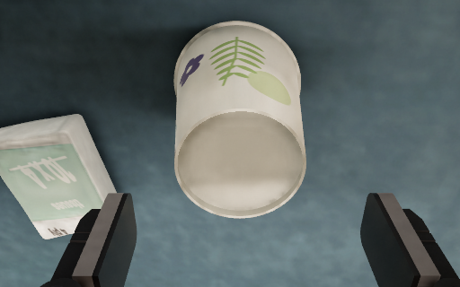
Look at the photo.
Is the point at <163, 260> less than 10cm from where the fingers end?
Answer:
no
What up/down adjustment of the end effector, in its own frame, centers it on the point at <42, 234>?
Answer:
9.5cm down
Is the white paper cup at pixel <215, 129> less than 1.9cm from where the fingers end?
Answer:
no
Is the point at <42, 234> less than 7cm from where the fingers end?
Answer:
no
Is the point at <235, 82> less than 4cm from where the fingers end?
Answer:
no
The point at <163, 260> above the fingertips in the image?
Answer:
no
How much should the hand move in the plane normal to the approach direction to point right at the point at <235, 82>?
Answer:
0.4cm left, 3.0cm up
